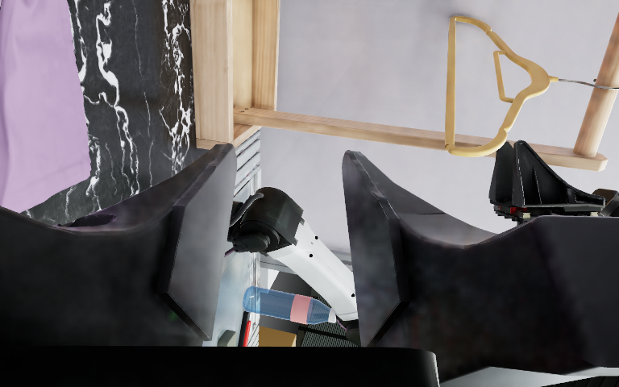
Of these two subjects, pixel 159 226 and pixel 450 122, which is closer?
pixel 159 226

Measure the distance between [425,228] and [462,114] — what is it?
2.691 ft

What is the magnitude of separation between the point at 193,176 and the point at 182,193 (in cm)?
1.3

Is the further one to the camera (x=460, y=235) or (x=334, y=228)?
(x=334, y=228)

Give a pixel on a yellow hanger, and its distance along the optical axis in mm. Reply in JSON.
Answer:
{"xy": [540, 82], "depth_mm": 585}

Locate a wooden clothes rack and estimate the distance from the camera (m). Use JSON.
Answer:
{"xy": [237, 72], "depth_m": 0.730}

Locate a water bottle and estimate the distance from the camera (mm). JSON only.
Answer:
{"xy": [290, 307], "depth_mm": 951}

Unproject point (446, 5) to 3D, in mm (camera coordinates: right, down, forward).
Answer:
(244, -336, 766)

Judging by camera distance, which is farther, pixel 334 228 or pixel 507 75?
pixel 334 228

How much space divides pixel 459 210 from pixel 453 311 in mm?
908

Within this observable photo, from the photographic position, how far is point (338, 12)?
2.665 feet

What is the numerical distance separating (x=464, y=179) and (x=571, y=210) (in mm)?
377

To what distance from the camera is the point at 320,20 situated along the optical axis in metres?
0.825

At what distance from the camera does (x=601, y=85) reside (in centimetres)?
57.9

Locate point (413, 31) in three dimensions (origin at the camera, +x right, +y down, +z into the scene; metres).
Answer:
(0.194, -0.300, 0.795)

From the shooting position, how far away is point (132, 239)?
6.9cm

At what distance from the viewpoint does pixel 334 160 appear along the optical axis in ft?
3.070

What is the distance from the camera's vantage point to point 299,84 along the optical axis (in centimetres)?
88.5

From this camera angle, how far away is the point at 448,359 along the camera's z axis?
0.201ft

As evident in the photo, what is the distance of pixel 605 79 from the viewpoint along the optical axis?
1.883 feet
